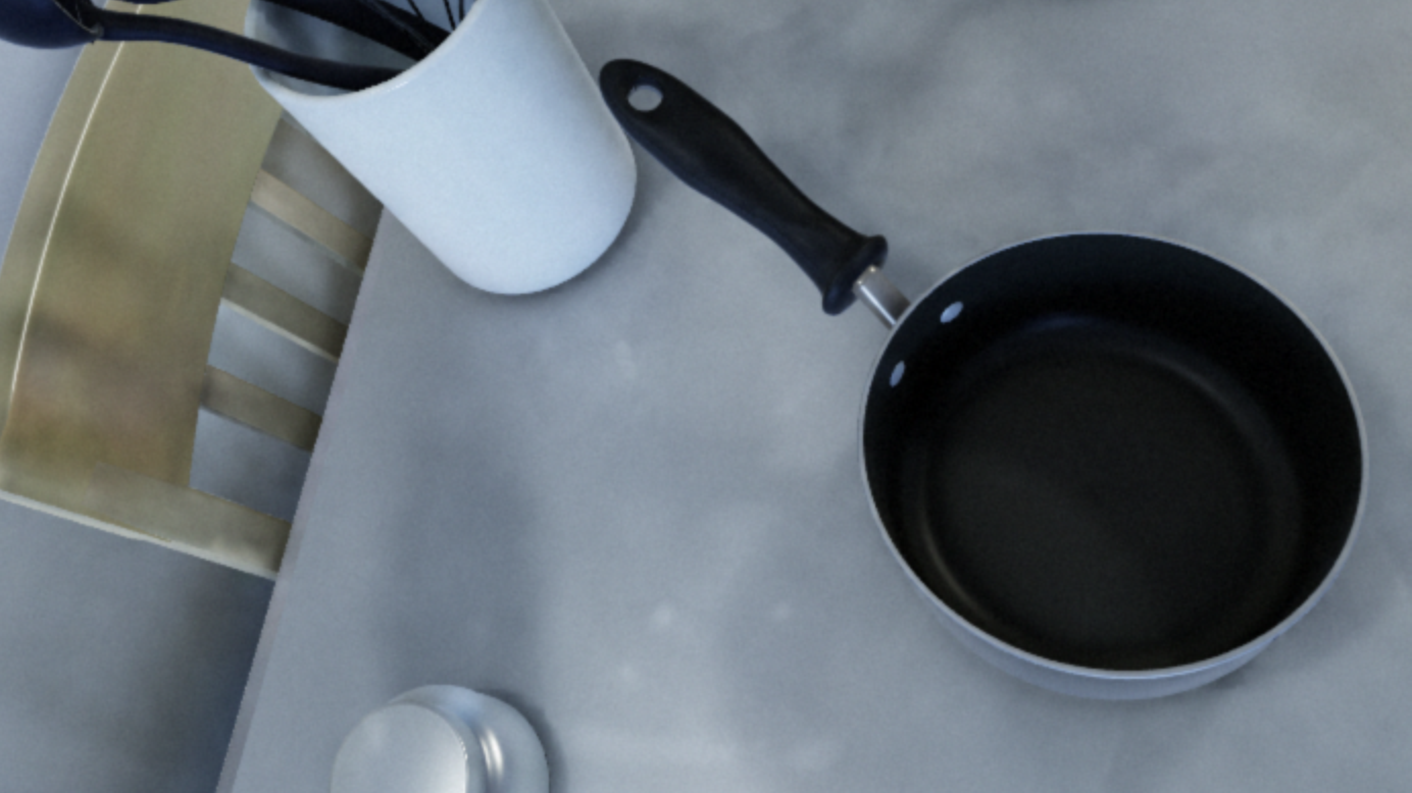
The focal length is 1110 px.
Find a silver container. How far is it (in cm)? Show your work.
Pixel: (382, 771)
Endpoints: (329, 786), (483, 786)
Size in the image = 483 - 329 = 154 px
True size ≈ 6.4 cm
Depth = focal length * true size / size in the image = 1110 * 6.4 / 154 = 46.1 cm
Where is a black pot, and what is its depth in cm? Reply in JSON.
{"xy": [1060, 531], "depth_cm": 44.6}
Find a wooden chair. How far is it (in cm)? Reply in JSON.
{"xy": [113, 323], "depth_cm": 53.9}
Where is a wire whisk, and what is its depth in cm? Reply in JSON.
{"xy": [413, 35], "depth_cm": 45.8}
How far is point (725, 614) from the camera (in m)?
0.481
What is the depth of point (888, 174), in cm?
54.9
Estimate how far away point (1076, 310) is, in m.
0.471
